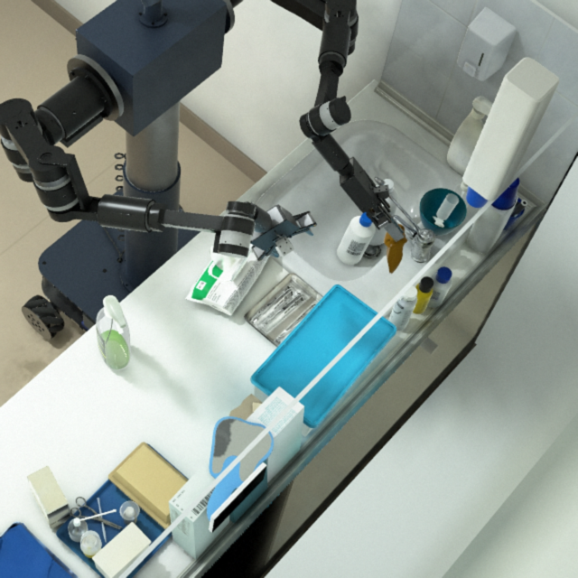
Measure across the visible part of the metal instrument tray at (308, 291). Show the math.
Real span: about 18.1 cm
Edge pixels: (259, 332), (306, 281)
Span in pixels = sqrt((306 - 259)^2 + (332 - 281)^2) = 69 px
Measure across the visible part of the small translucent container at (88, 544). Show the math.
Real span: about 5.0 cm
Edge pixels: (82, 550), (99, 535)
Span in pixels = sqrt((99 - 82)^2 + (550 - 535)^2) = 23 px
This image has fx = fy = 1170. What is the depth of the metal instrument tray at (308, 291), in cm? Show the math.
Distance from the camera = focal length * real span / span in pixels = 1170 * 18.1 / 69 = 306.9 cm
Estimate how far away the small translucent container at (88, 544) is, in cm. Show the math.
Distance from the camera = focal length * real span / span in pixels = 1170 * 5.0 / 23 = 254.3 cm
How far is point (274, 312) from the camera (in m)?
2.931
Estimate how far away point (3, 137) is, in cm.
251.9
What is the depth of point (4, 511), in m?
2.621
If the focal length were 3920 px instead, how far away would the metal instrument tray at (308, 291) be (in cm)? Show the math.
Distance from the camera = focal length * real span / span in pixels = 3920 * 18.1 / 69 = 1028.3 cm
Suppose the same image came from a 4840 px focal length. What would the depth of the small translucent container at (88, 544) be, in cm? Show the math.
Distance from the camera = focal length * real span / span in pixels = 4840 * 5.0 / 23 = 1052.2 cm
